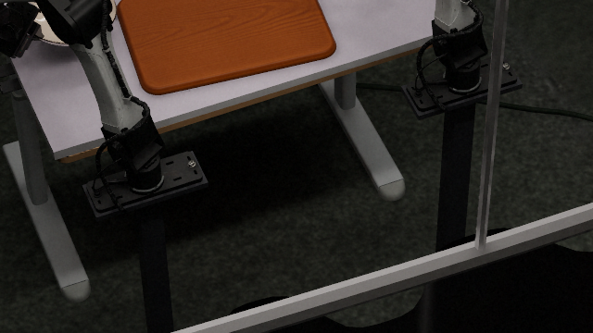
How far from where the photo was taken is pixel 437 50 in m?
3.758

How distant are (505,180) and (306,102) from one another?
0.494m

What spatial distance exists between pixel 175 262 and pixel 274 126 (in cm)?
43.6

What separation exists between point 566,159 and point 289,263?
0.672 metres

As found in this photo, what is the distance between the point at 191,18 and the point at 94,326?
2.429 ft

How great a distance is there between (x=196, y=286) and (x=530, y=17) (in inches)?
42.86

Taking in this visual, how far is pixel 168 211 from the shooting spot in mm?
4505

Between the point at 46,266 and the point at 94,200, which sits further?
the point at 46,266

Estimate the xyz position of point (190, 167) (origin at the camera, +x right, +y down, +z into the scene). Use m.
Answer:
(-0.189, 0.002, 3.710)

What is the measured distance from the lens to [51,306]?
434.2 cm

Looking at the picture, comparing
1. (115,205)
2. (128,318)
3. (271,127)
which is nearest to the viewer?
(115,205)

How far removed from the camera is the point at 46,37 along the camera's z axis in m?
3.858

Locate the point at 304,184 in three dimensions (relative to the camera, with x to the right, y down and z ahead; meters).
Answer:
(0.017, 0.039, 4.550)

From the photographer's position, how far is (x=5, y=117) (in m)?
4.688

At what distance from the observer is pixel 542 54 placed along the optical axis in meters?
4.796

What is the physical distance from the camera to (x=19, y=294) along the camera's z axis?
14.314ft

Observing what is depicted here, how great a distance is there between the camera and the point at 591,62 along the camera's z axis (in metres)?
4.778

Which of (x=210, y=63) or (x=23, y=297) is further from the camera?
(x=23, y=297)

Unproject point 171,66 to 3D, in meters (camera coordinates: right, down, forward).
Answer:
(-0.232, -0.187, 3.873)

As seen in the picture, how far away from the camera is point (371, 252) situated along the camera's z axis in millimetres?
4426

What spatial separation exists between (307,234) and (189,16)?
2.294ft

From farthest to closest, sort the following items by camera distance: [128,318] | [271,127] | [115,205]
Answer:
[271,127]
[128,318]
[115,205]
